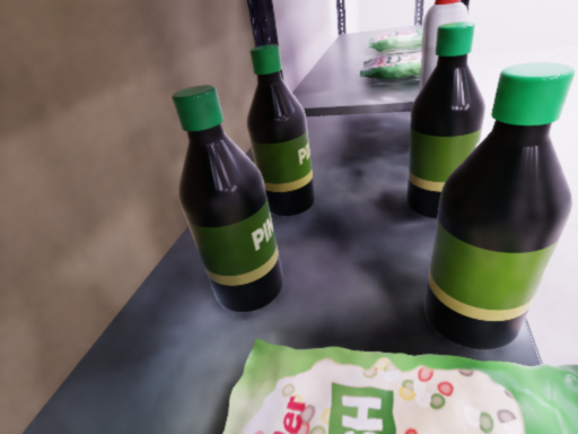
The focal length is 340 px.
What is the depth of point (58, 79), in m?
0.292
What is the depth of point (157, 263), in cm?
41.3
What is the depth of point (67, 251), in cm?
30.5
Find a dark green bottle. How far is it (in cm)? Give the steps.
Position in the image: (289, 193)
Edge pixels: (268, 73), (291, 215)
Span in the image = sqrt((291 - 268)^2 + (215 - 73)^2) = 144 px
Physical span ≈ 17.2 cm
Depth = focal length * physical span / span in the image = 340 * 17.2 / 144 = 40.6 cm
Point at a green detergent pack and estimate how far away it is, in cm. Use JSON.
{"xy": [403, 62], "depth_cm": 87.5}
